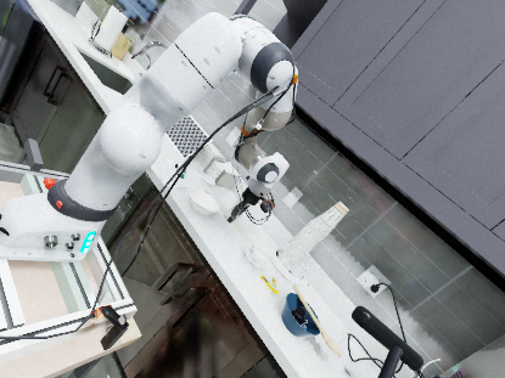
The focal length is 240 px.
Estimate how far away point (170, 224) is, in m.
1.020
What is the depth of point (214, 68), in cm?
47.1
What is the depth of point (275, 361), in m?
0.782
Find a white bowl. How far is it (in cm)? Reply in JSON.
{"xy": [203, 199], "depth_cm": 112.6}
